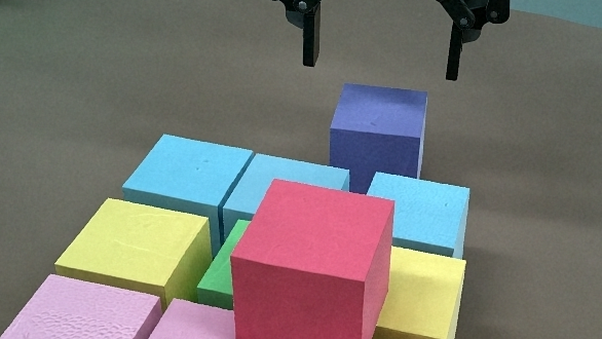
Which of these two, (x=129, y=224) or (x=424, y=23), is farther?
(x=424, y=23)

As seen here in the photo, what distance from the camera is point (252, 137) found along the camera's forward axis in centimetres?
69.9

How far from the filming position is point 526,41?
0.833 m

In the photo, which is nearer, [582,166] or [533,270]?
[533,270]

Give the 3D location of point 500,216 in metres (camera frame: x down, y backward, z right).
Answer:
(0.032, -0.619, 0.138)

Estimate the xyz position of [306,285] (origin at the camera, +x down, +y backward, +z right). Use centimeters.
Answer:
(5.1, -40.0, 0.2)

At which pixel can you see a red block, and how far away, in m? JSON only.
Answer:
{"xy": [314, 262], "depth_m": 0.400}

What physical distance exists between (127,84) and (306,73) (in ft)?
0.482

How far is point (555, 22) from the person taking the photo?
0.865 m

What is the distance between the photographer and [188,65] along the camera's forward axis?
2.588 feet

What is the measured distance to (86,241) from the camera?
0.503 meters

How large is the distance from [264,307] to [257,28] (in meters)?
0.472

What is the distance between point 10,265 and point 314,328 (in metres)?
0.247

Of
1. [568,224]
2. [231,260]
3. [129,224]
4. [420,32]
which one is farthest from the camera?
[420,32]

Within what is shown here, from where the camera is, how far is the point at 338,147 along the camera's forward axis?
23.85 inches

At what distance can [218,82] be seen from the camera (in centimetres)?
76.5

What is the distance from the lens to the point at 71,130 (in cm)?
70.4

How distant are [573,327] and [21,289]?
33.2 centimetres
